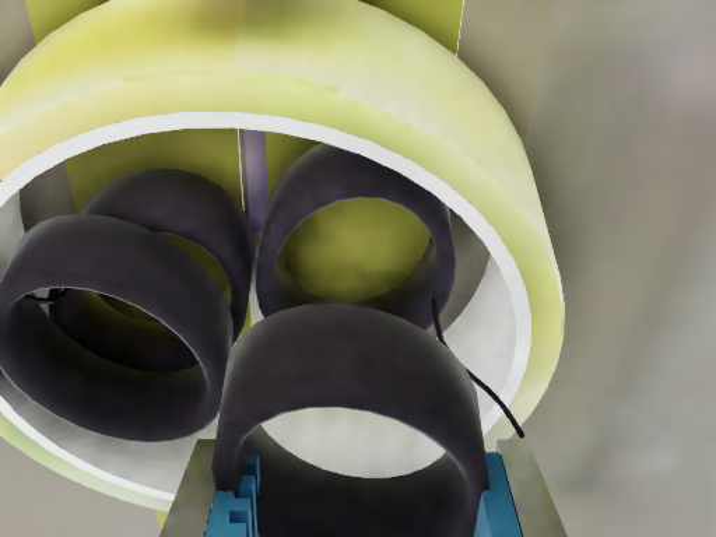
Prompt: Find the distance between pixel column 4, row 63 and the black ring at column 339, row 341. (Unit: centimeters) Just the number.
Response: 6

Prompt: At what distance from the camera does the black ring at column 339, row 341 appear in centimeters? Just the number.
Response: 8

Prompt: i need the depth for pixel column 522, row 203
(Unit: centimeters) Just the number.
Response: 10

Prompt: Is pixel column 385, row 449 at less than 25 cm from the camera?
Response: Yes.

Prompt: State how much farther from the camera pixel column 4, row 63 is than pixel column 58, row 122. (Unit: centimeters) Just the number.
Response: 2

